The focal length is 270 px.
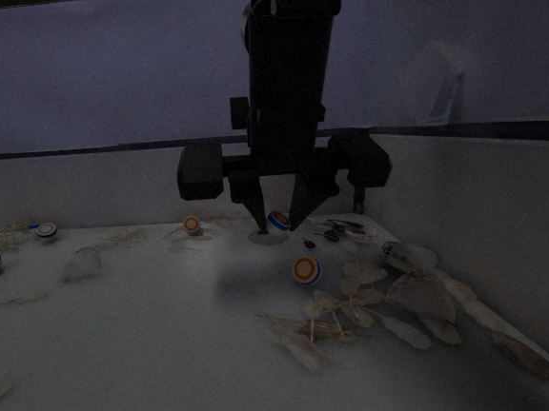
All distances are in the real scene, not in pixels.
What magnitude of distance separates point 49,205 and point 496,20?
605 mm

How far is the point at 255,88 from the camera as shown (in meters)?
0.197

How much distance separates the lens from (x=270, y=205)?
45.7 centimetres

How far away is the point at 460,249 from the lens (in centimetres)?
26.0

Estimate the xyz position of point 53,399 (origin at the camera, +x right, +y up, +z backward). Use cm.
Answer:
(-13.5, -11.9, -14.9)

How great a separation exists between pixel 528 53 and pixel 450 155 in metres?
0.088

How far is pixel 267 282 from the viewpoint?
274mm

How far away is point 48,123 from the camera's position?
39.3 centimetres

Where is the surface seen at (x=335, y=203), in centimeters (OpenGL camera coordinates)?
(9.7, 0.4, -46.5)

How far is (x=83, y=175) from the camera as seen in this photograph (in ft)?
1.375

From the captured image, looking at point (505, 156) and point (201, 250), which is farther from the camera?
point (201, 250)

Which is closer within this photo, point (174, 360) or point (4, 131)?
point (174, 360)

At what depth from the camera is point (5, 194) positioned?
41.5cm

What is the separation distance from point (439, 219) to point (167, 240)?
0.336 metres

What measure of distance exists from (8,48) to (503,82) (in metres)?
0.601

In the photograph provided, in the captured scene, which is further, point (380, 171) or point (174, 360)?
point (380, 171)

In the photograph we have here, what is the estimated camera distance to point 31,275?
11.55 inches
